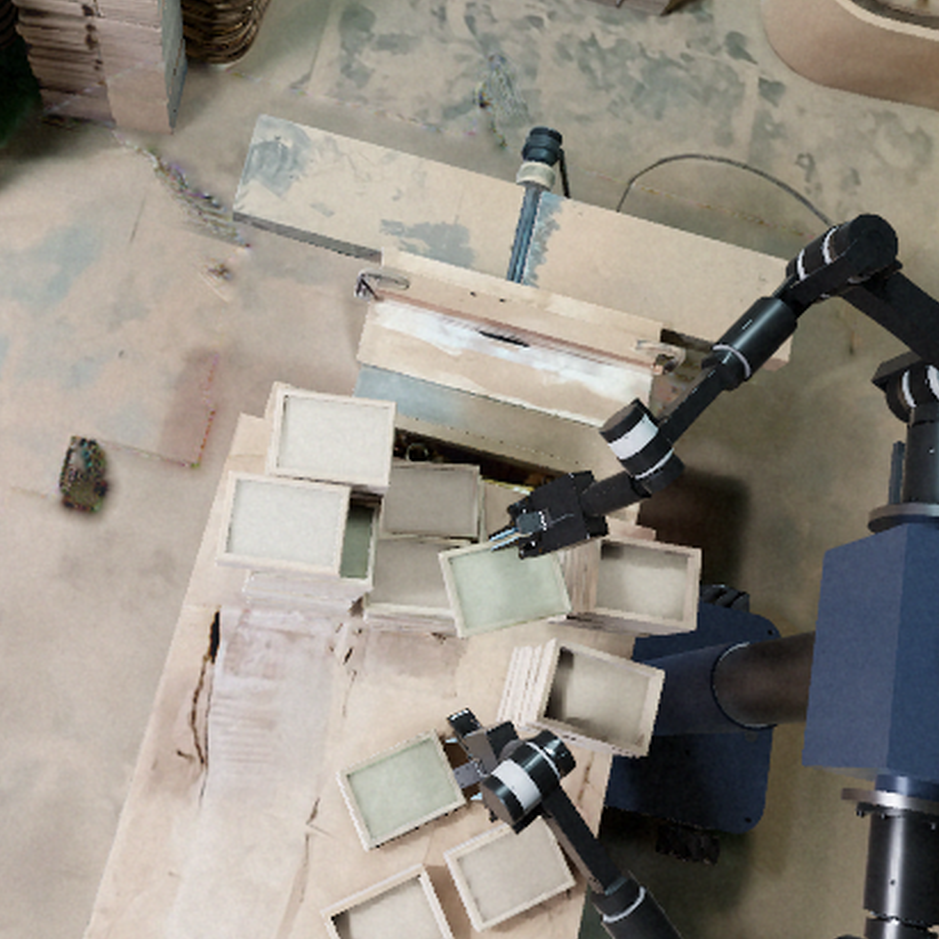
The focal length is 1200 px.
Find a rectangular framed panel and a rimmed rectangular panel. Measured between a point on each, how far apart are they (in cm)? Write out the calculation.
Rectangular framed panel: at (519, 880), depth ≈ 195.9 cm
Rimmed rectangular panel: at (426, 777), depth ≈ 198.1 cm
Difference across the image ≈ 22.2 cm
Depth difference = 198.1 - 195.9 = 2.2 cm
Distance = √(difference across the image² + depth difference²) = √(22.2² + 2.2²) = 22.3 cm
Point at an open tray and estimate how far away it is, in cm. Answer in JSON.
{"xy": [380, 917], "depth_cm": 195.4}
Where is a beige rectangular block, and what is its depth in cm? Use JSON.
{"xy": [138, 90], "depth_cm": 292.8}
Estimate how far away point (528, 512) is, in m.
1.717
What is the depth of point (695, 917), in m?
2.780
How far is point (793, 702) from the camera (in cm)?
181.0
